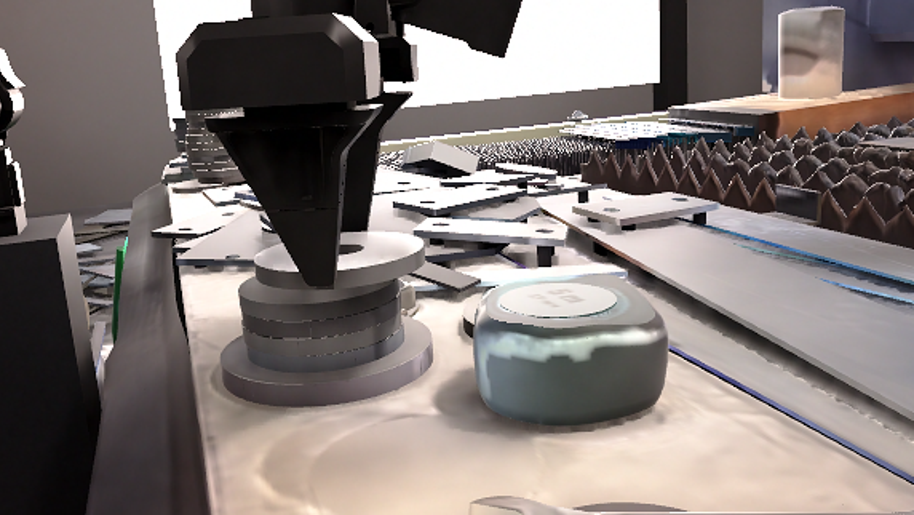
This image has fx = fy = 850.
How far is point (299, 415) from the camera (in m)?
0.35
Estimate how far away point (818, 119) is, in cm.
129.3
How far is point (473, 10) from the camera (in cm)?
32.3
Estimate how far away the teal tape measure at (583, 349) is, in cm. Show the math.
Actual size ≈ 7.3 cm
Edges: (474, 360), (667, 342)
Size in pixels = √((667 − 474)² + (360 − 342)²) = 194 px
Distance from the camera = focal length × actual size / size in pixels = 850 × 7.3 / 194 = 32.0 cm
